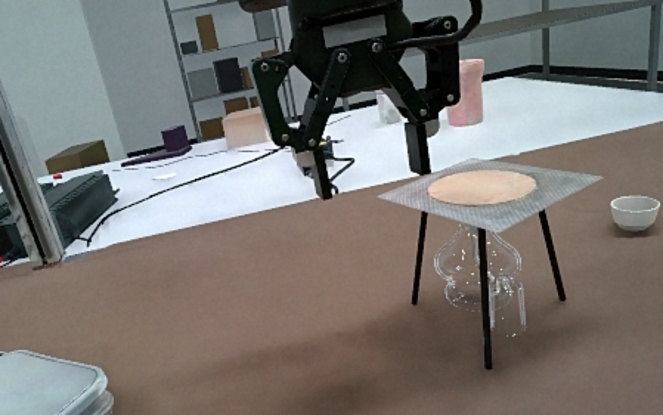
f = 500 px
Measured from the camera, the closer of the point at x=174, y=377 and the point at x=643, y=108 is the point at x=174, y=377.
Measured from the camera, the closer of the crucible @ x=632, y=208 and the black tripod stand @ x=483, y=232 is the black tripod stand.
Measured from the camera, the closer of the point at x=426, y=214 and the point at x=281, y=403 is the point at x=281, y=403.
Measured from the camera, the closer of the point at x=606, y=312 and the point at x=428, y=399 is the point at x=428, y=399.
The z-distance from the camera to the wire gauze @ x=479, y=189 is 42.3 cm.
The point at x=309, y=405 sits 38.3 cm from the camera.
